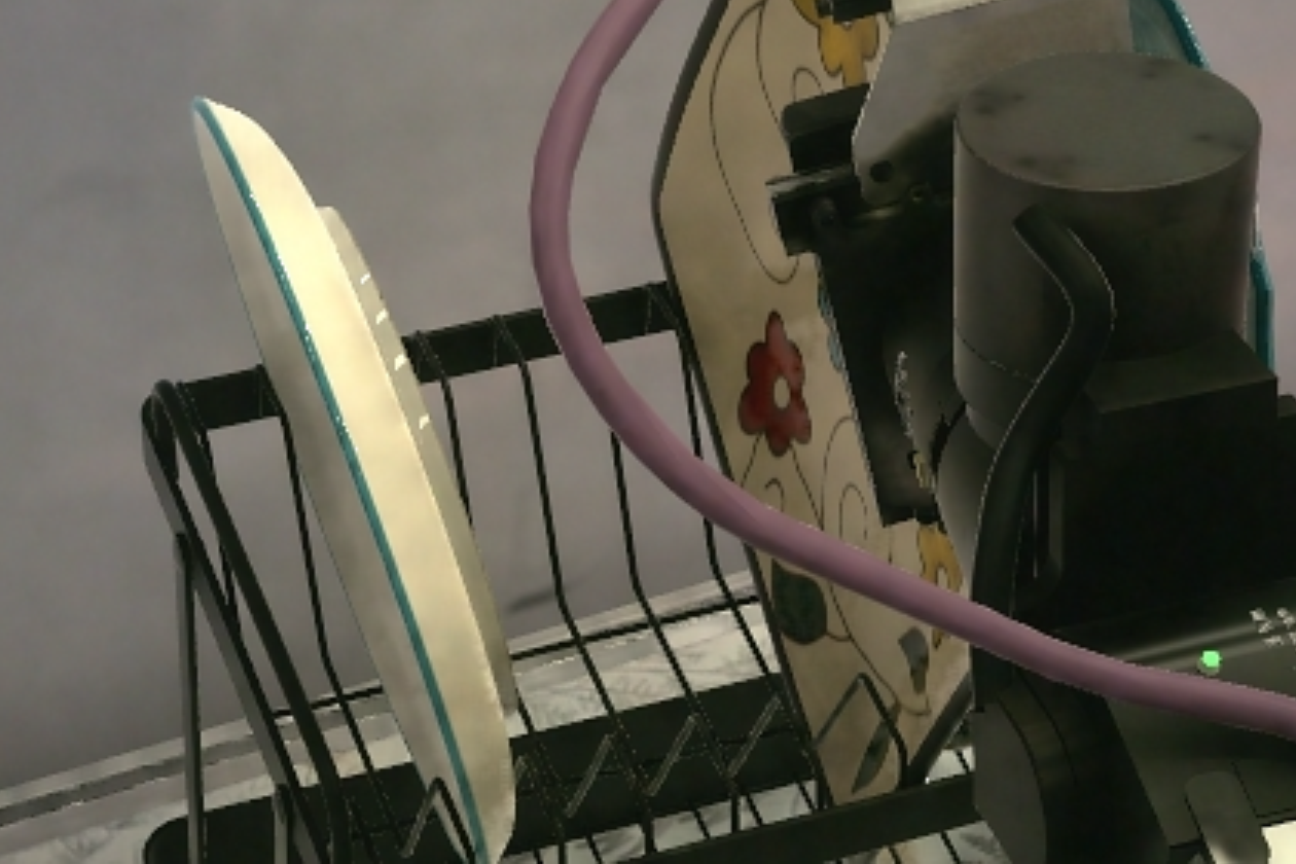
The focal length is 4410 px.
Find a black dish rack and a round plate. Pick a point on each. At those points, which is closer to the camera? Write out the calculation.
Black dish rack: pixel (739, 723), depth: about 137.7 cm
Round plate: pixel (328, 291), depth: about 101.5 cm
Comparison: 101.5 < 137.7
Answer: round plate
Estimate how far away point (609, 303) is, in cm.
123.2
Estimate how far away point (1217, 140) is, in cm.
81.6
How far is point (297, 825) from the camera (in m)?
1.08
